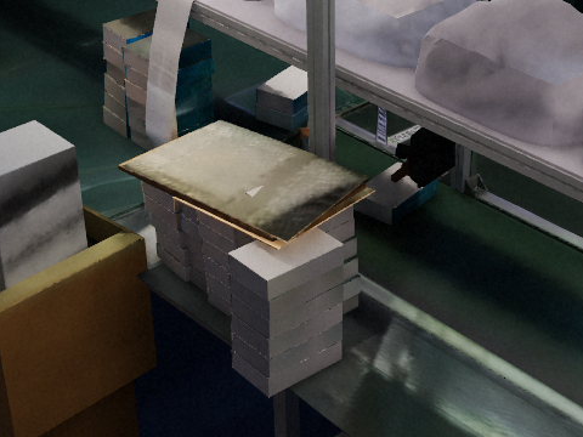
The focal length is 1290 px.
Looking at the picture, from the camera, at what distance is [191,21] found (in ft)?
12.008

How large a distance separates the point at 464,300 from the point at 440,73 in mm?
510

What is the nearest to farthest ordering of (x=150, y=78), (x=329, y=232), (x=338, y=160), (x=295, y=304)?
(x=295, y=304), (x=329, y=232), (x=150, y=78), (x=338, y=160)

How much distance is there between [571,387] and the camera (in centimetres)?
230.1

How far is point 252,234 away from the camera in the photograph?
2.255 m

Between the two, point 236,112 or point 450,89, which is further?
point 236,112

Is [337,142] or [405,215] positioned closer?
[405,215]

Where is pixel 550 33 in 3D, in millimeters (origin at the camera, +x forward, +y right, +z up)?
(2196, 442, 315)

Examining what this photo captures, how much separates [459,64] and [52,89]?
1.425 m

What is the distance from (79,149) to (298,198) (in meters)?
0.897

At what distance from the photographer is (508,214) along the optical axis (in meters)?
2.786

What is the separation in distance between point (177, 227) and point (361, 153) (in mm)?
637

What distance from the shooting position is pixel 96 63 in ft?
11.273

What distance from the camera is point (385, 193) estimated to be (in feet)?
9.163

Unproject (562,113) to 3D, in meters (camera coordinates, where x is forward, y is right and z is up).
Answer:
(2.098, 0.441, 0.171)

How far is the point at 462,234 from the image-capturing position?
2729 millimetres

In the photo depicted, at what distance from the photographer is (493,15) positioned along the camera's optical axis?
2275 millimetres
